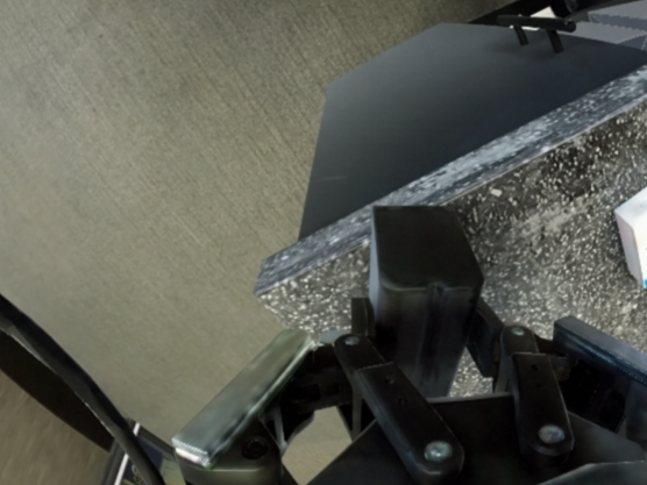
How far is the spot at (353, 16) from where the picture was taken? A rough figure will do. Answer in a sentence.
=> The spot at (353, 16) appears at a camera distance of 0.85 m.
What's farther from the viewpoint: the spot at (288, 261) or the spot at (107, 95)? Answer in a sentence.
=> Between the spot at (288, 261) and the spot at (107, 95), the object deeper in the scene is the spot at (107, 95).
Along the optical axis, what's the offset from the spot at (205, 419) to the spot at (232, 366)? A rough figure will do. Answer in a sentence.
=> Subtracting the depth of the spot at (205, 419) from that of the spot at (232, 366) gives 1.51 m.
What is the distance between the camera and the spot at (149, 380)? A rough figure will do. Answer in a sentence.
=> The range from the camera to the spot at (149, 380) is 1.70 m.
